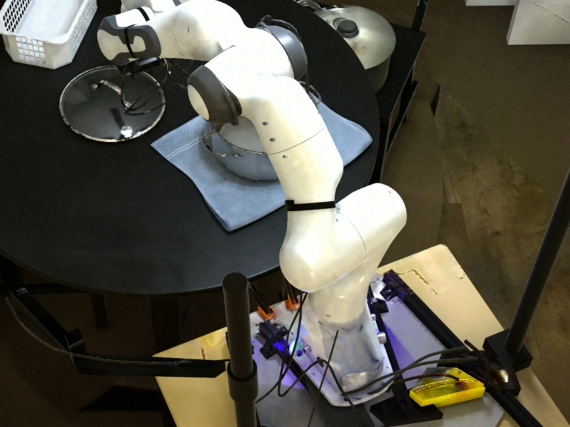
From the lens, the white plastic basket near [47, 42] is about 8 ft away.
The estimated depth of the spot at [90, 44] from the camera is 9 ft.
The range from the camera to the spot at [224, 219] is 8 ft.
A straight line from the spot at [317, 99] to the white plastic basket near [47, 42] would be 2 ft long.
Measured from the camera, the farther of the spot at [317, 99] and the spot at [402, 115] is the spot at [402, 115].
The real-world distance between the spot at [333, 73] and the spot at [402, 115] is approximately 2 ft.
The image puts the spot at [164, 219] at a depth of 8 ft.
Measured from the camera, the spot at [333, 73] is 9 ft away.
